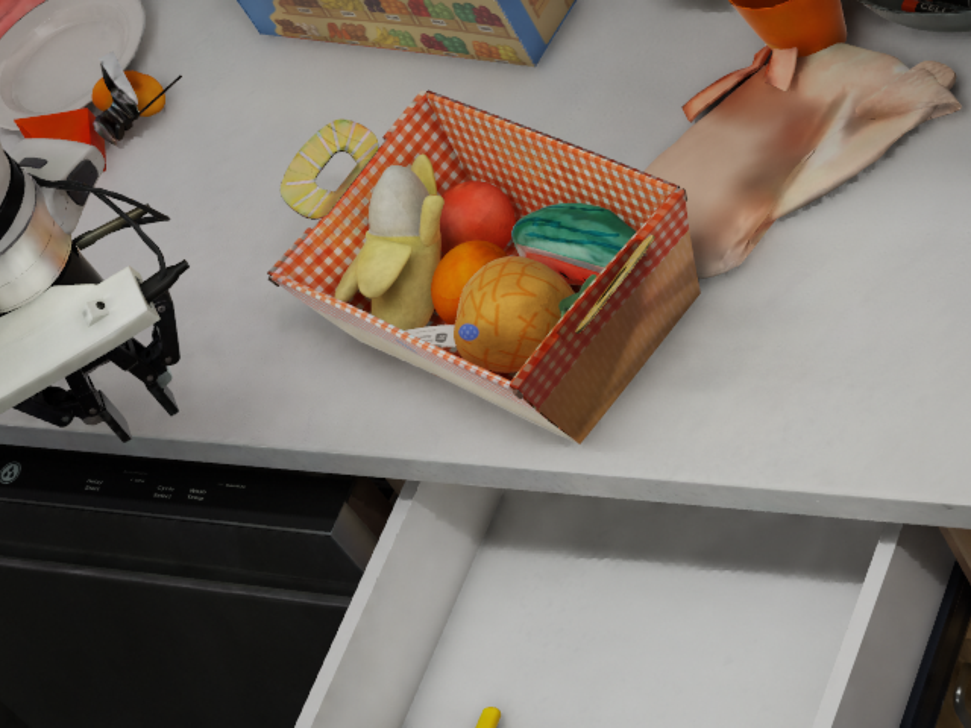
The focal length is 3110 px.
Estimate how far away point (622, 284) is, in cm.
203.1
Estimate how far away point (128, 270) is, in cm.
196.3
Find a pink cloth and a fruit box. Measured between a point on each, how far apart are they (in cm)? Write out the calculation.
Pink cloth: pixel (774, 141), depth ≈ 215.3 cm
Fruit box: pixel (600, 338), depth ≈ 203.9 cm
Gap in the image plane ≈ 18.5 cm
Depth gap = 215.3 − 203.9 = 11.4 cm
Total distance = √(gap in the image plane² + depth gap²) = √(18.5² + 11.4²) = 21.7 cm
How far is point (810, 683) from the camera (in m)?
2.078
